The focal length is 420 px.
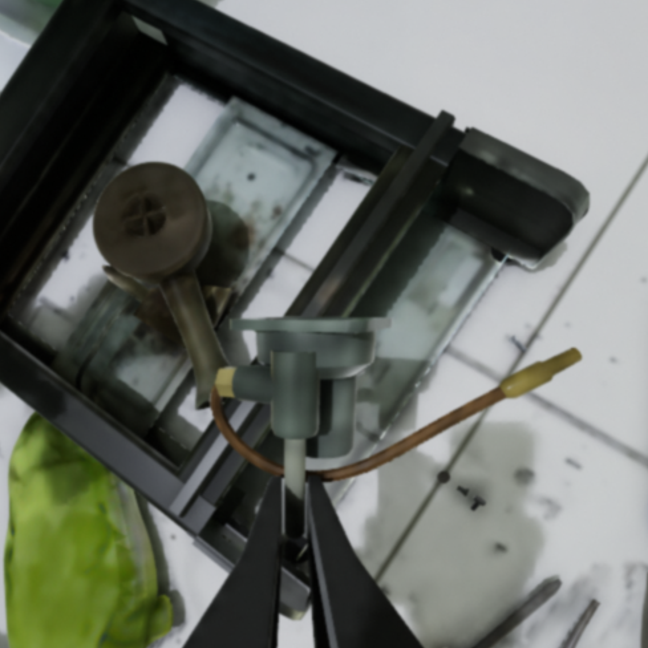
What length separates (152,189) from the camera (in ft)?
0.844

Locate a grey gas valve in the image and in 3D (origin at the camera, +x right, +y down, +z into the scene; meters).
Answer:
(295,357), at (-0.010, 0.012, 0.106)

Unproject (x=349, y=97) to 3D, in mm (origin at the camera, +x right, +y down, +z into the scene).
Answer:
(6, -112, 261)

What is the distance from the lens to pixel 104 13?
0.293 m

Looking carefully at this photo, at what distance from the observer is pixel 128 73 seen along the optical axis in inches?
13.96

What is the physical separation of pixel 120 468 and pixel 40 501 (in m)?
0.095

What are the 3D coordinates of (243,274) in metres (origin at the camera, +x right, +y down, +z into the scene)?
(-0.063, -0.025, 0.298)

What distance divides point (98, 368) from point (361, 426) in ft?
0.626

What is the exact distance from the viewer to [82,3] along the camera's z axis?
0.970 feet

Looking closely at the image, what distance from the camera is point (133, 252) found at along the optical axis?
24.7 cm

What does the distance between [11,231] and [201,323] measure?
0.195 metres

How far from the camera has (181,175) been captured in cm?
26.1

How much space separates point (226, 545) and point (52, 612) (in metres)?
0.112

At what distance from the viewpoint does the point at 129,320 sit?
0.296 m

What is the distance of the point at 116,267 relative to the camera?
24.7 cm
